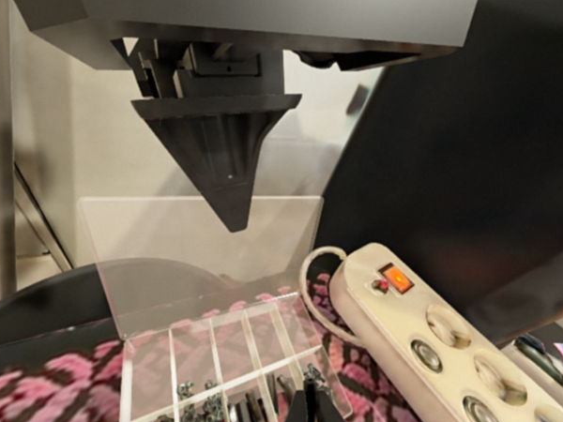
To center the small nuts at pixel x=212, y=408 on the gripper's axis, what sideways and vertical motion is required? 5.8 cm left and 3.7 cm down
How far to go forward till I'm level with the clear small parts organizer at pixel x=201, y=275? 4.8 cm
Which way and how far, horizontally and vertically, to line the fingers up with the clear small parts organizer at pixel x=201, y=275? 6.7 cm left and 4.5 cm up
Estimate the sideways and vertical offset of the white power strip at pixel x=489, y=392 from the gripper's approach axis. 14.1 cm right and 4.6 cm down
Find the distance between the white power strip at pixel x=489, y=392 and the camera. 15.7 cm
